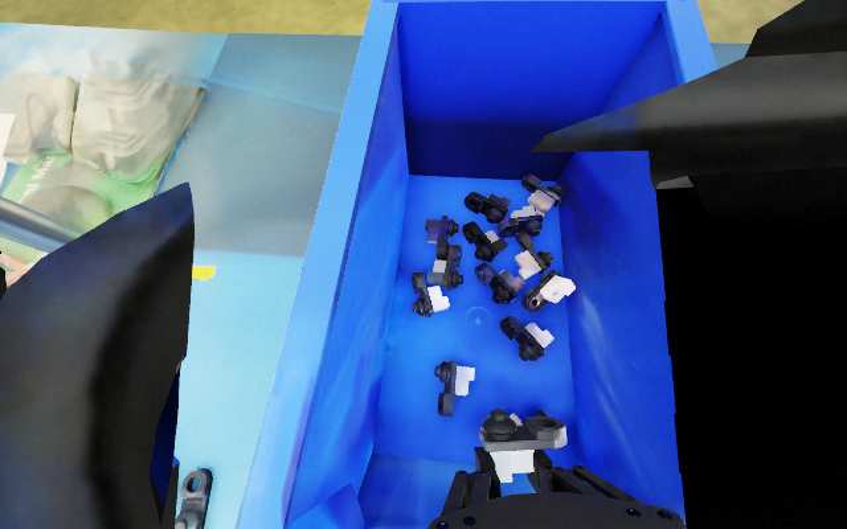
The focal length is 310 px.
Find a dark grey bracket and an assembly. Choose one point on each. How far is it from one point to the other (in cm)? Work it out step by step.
Dark grey bracket: pixel (539, 435), depth ≈ 16.4 cm
Assembly: pixel (519, 221), depth ≈ 31.8 cm
Difference in the image plane ≈ 13.8 cm
Depth difference = 31.8 − 16.4 = 15.4 cm
Total distance = √(difference in the image plane² + depth difference²) = √(13.8² + 15.4²) = 20.7 cm
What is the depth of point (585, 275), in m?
0.268
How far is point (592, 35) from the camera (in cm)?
21.0
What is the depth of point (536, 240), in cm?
33.1
